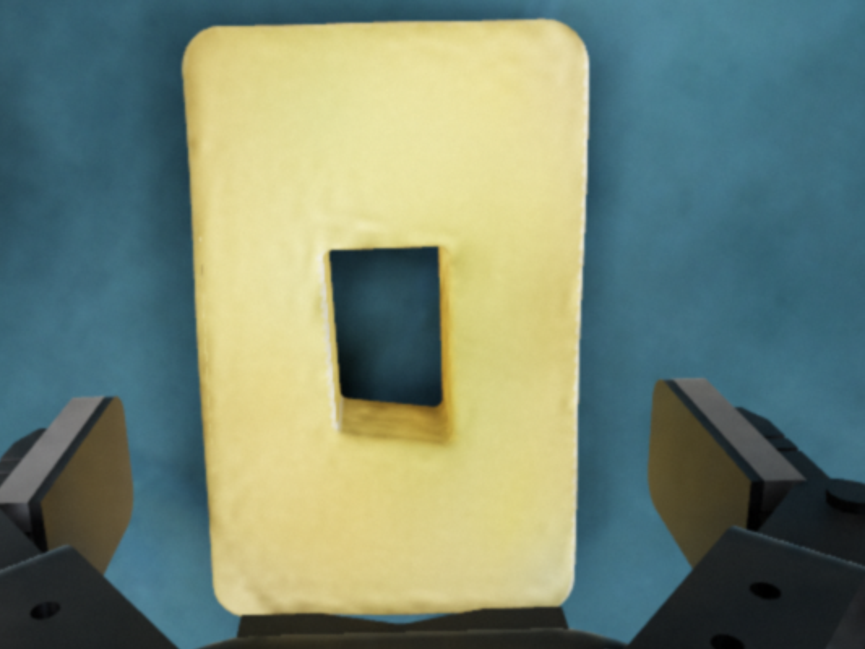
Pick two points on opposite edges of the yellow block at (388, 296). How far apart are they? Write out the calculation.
True size ≈ 11.2 cm
Opposite edges: (384, 22), (393, 614)
Size in the image = sqrt((393 - 384)^2 + (614 - 22)^2) = 592 px
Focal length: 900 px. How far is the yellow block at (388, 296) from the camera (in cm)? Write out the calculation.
Distance from the camera = focal length * true size / size in the image = 900 * 11.2 / 592 = 17.0 cm
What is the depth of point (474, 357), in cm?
16.8
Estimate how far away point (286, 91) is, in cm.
15.8
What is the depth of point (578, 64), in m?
0.157
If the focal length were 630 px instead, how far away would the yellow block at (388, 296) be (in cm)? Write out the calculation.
Distance from the camera = focal length * true size / size in the image = 630 * 11.2 / 592 = 11.9 cm
